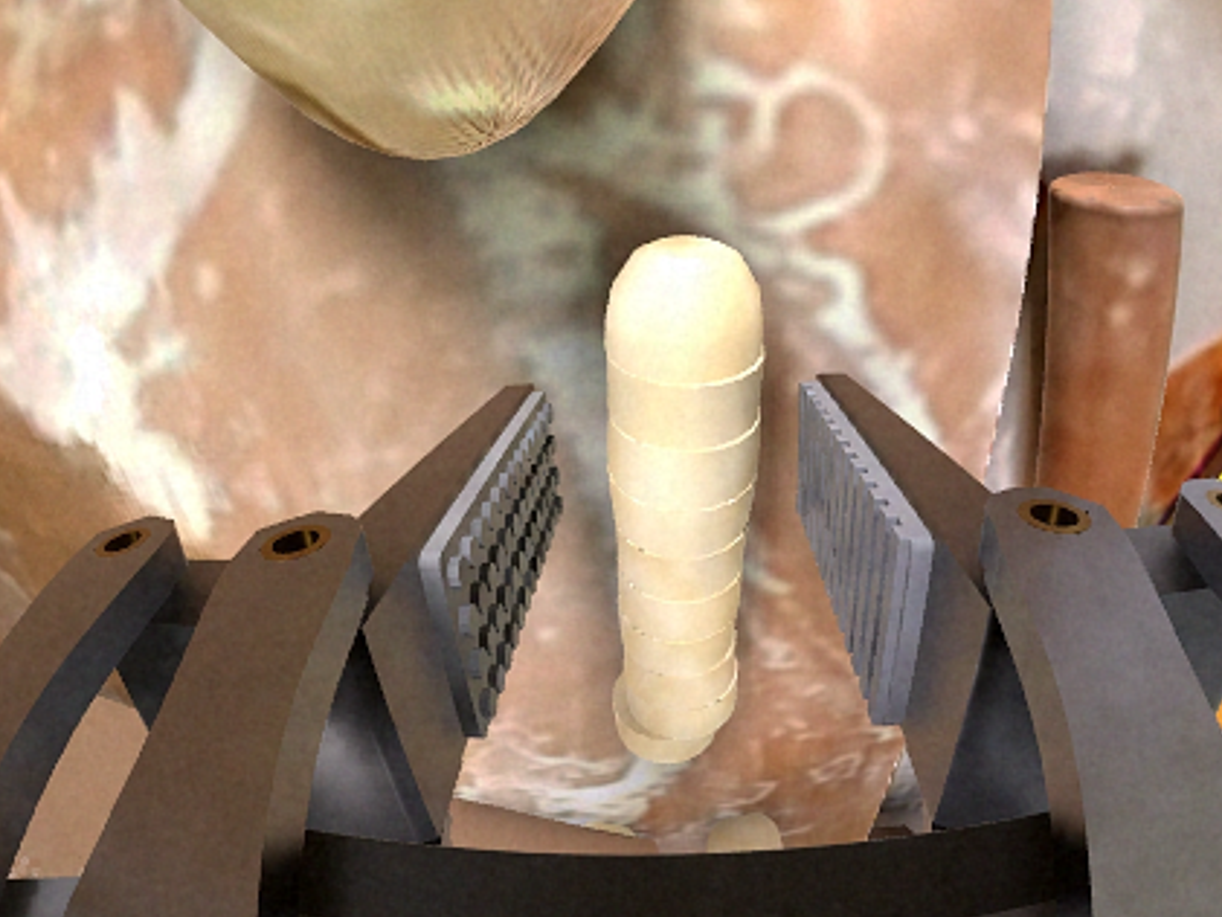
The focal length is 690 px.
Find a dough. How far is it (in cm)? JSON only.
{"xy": [683, 483], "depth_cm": 10.7}
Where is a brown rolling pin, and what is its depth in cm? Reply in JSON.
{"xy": [1084, 381], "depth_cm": 12.7}
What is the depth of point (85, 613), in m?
0.037
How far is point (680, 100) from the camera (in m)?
0.095
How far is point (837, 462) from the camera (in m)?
0.081
